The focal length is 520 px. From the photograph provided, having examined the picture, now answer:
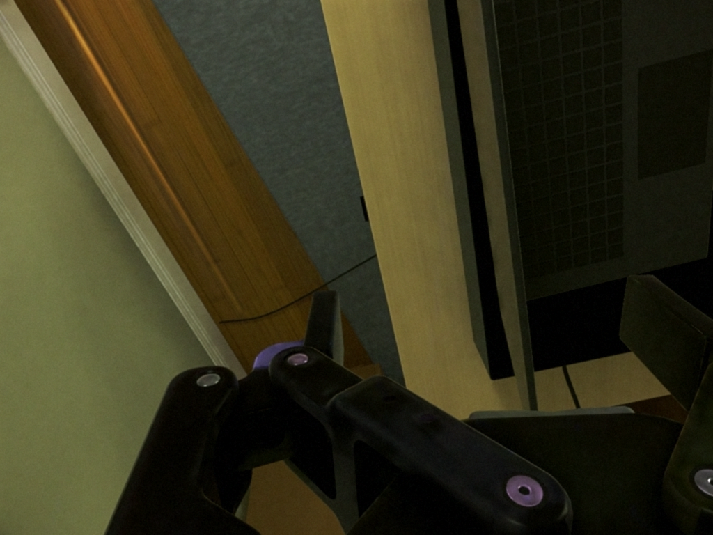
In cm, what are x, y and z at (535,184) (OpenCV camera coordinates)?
(18.1, -8.3, 52.4)

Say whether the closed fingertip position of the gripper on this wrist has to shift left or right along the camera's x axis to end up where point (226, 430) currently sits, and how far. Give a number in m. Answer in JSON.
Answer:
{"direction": "left", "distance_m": 0.064}

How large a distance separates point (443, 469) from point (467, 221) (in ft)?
1.715

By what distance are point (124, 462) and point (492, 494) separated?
3.949 feet

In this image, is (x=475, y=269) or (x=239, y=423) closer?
(x=239, y=423)

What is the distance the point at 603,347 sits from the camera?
64.4 centimetres

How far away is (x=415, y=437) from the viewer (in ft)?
0.265

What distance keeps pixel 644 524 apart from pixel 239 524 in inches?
2.22

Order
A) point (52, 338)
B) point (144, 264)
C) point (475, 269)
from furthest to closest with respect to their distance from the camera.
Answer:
point (144, 264) > point (52, 338) > point (475, 269)

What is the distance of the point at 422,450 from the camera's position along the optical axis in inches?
3.08

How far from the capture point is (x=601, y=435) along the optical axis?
0.293 feet

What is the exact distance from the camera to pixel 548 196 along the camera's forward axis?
531 millimetres

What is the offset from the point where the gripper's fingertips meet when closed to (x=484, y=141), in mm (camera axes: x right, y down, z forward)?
(55, -100, 203)

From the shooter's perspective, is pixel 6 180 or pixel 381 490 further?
pixel 6 180

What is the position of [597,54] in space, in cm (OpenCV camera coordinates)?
(21.7, -19.2, 47.0)

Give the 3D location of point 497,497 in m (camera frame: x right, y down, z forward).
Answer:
(0.019, 0.030, 0.069)

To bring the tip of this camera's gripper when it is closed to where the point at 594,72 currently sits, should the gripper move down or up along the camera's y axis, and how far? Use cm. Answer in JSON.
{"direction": "up", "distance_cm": 18.7}

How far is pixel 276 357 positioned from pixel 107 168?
4.950ft

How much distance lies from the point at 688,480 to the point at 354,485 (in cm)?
5.3

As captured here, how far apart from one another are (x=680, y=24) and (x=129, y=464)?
1.187m

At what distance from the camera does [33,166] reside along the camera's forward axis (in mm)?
1151

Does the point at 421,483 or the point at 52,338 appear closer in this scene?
the point at 421,483

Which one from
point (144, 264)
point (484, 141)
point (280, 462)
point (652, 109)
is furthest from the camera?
point (280, 462)

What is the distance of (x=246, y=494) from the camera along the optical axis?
1.568 meters

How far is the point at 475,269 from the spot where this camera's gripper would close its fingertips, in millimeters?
434

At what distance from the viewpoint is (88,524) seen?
0.940 m

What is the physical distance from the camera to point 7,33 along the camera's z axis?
122.0 centimetres
